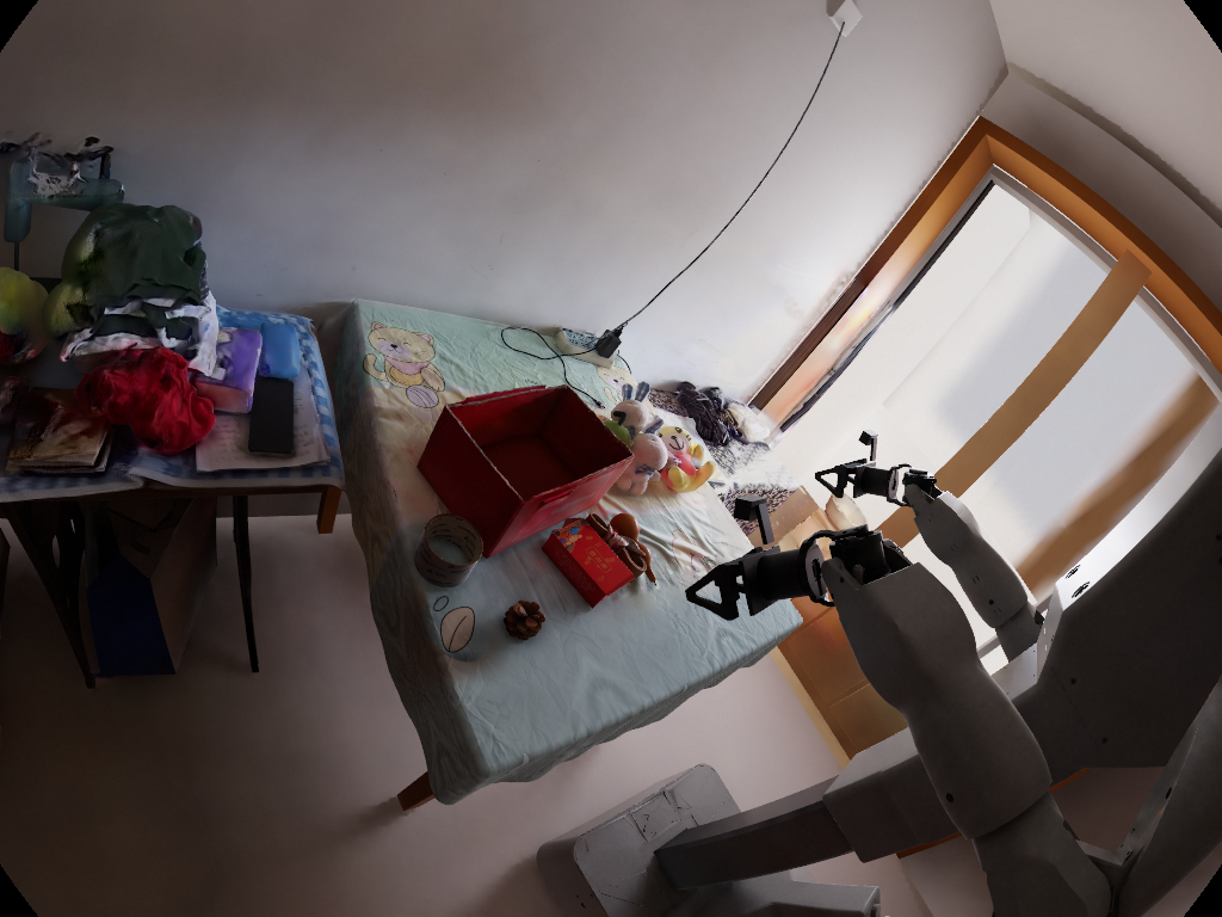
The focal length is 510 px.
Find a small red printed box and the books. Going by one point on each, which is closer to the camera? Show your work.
Small red printed box: at (580, 553), depth ≈ 72.1 cm
Books: at (72, 443), depth ≈ 36.4 cm
Depths: 36.4 < 72.1
Closer: books
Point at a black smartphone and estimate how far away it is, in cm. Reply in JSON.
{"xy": [267, 414], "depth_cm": 60.5}
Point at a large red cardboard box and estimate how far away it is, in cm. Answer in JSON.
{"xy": [523, 466], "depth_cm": 84.3}
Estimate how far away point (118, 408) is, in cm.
41.6
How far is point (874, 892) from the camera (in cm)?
60.9
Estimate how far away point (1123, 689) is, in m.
0.33
